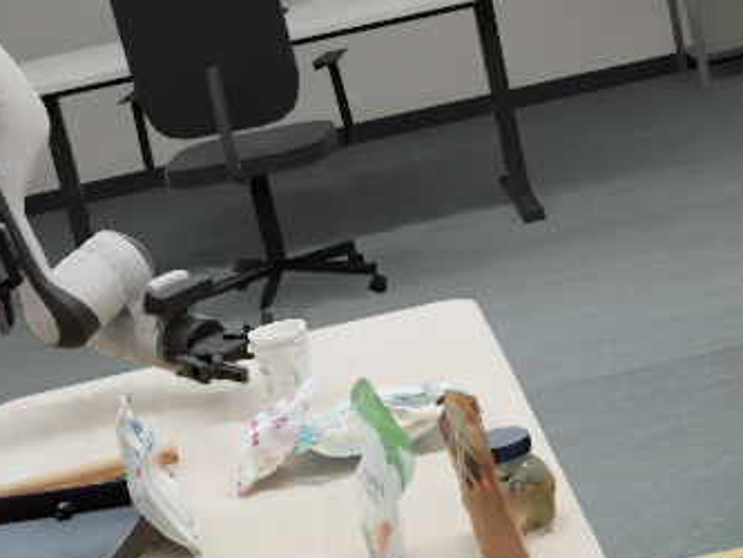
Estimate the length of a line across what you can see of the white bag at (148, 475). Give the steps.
Real span ≈ 16.0 cm
Edge pixels: (118, 417), (185, 546)
Apparent span = √((185 − 118)² + (546 − 417)²) = 145 px
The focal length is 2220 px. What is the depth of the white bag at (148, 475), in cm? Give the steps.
Depth = focal length × real span ÷ apparent span = 2220 × 16.0 ÷ 145 = 245.0 cm
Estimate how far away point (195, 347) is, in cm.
286.3
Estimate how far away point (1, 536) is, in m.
2.534
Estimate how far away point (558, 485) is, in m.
2.338
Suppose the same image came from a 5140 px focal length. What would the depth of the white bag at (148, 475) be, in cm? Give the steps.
Depth = focal length × real span ÷ apparent span = 5140 × 16.0 ÷ 145 = 567.2 cm
